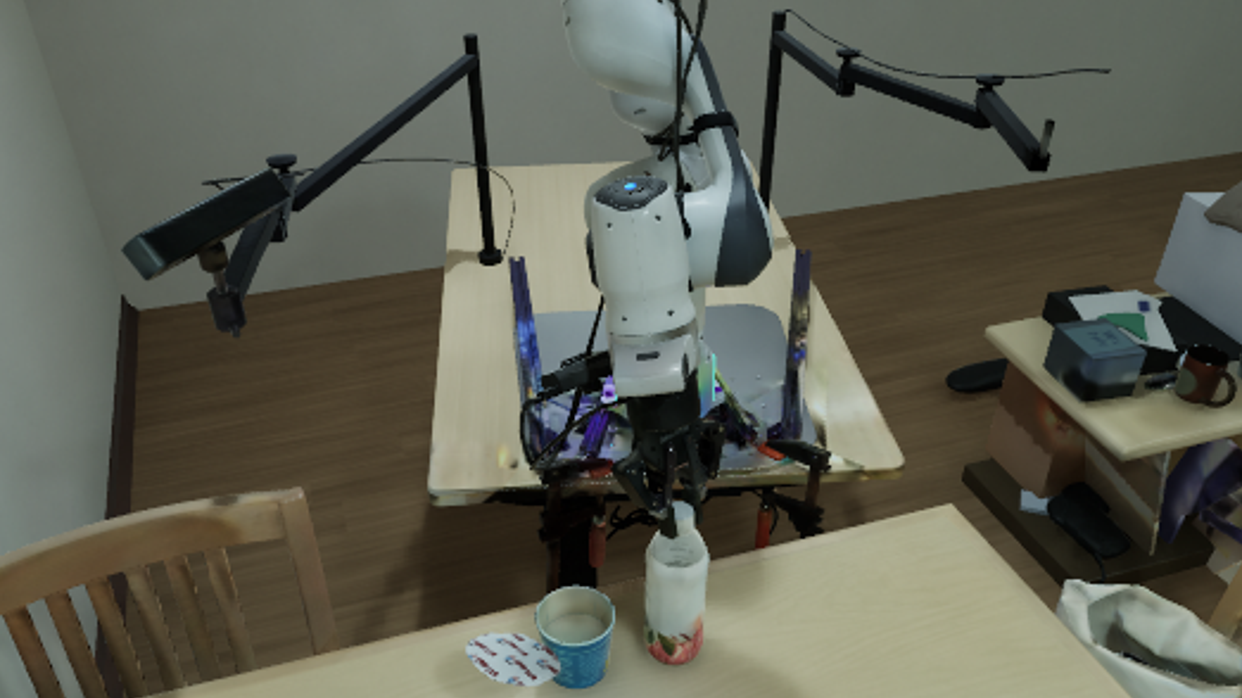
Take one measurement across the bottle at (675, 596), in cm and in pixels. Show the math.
True size ~ 6.3 cm
Opposite edges: (646, 596), (705, 597)
Size in pixels = sqrt((705 - 646)**2 + (597 - 596)**2) = 59 px
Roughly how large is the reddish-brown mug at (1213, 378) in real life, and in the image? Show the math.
True size ~ 11.3 cm
Opposite edges: (1180, 368), (1236, 386)
Size in pixels = sqrt((1236 - 1180)**2 + (386 - 368)**2) = 59 px
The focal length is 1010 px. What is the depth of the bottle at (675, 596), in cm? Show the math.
Distance = focal length * true size / size in pixels = 1010 * 6.3 / 59 = 107.8 cm
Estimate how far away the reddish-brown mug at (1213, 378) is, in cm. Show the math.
Distance = focal length * true size / size in pixels = 1010 * 11.3 / 59 = 193.4 cm
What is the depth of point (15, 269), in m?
2.130
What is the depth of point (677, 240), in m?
0.921
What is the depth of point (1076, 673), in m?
1.129
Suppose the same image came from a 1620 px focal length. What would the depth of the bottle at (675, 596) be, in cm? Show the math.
Distance = focal length * true size / size in pixels = 1620 * 6.3 / 59 = 173.0 cm
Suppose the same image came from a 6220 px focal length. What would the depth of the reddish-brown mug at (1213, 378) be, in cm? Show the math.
Distance = focal length * true size / size in pixels = 6220 * 11.3 / 59 = 1191.3 cm
